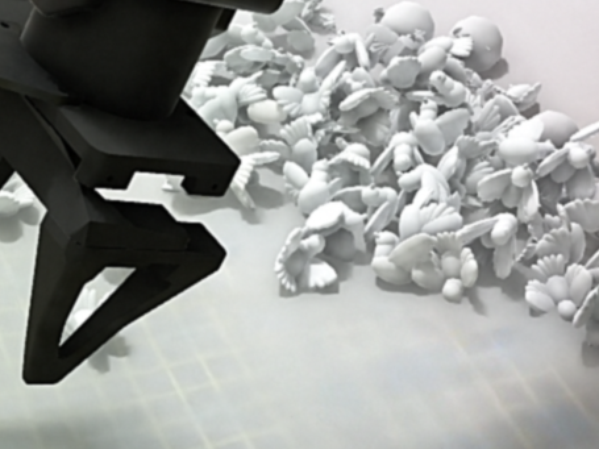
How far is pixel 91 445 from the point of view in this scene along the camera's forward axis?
0.667 m

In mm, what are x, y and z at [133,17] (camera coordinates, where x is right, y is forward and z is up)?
(-52, 542, 65)

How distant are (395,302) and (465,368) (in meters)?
0.048

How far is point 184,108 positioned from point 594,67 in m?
0.377

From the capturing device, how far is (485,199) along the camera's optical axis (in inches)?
31.37

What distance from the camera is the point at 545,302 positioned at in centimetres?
76.3

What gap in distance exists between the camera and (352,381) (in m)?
0.714

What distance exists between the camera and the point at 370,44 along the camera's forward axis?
86.4 cm

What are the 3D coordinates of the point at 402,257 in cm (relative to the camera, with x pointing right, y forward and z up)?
(4.5, 75.8, -1.5)

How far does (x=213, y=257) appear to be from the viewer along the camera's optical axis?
1.878 ft

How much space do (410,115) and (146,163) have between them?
1.021ft

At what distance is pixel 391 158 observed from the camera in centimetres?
81.4

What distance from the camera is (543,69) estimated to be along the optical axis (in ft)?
2.978

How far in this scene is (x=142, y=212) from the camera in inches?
22.03

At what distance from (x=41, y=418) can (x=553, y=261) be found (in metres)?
0.243

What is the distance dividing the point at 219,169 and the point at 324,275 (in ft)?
0.651

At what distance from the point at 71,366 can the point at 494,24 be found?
387mm

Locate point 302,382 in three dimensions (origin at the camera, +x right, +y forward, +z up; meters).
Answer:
(0.001, 0.710, -0.065)
